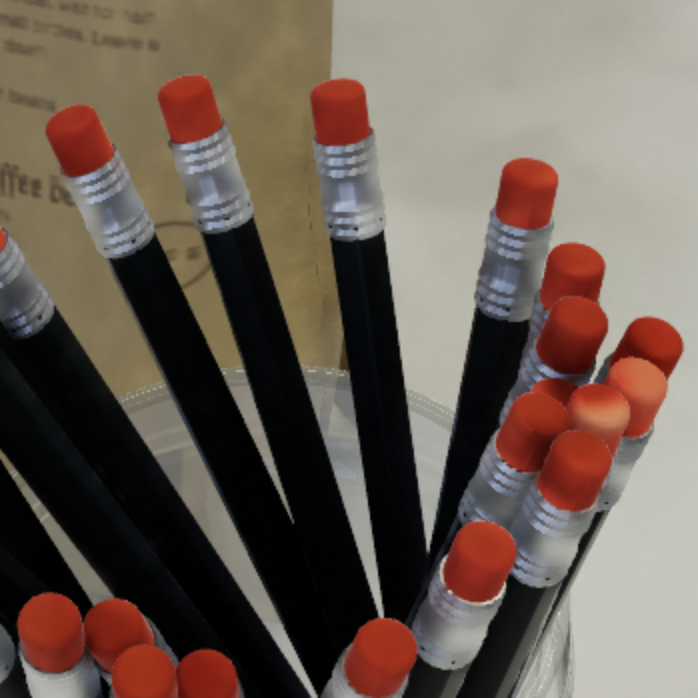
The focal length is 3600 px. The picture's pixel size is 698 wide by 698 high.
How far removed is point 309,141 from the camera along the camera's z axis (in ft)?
1.863

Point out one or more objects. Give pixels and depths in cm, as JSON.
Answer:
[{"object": "black pencil", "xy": [53, 693], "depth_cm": 39.5}]

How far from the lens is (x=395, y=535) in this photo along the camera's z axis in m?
0.471

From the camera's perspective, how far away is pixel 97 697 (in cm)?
40.4

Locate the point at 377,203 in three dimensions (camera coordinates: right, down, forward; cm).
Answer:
(0.4, -1.8, 45.1)

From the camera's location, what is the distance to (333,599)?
18.96 inches

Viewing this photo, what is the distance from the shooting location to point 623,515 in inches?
24.79

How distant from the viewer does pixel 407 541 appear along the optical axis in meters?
0.471

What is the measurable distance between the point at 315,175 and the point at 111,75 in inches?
1.52

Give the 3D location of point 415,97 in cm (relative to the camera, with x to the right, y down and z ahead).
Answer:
(1.3, -4.9, 70.5)

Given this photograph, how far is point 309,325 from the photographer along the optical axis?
1.966ft

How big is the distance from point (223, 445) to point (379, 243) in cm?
3.7

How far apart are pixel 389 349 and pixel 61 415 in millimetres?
43

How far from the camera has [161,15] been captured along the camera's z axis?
550 mm

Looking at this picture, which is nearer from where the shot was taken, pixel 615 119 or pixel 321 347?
pixel 321 347

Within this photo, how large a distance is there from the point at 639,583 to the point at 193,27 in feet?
0.442
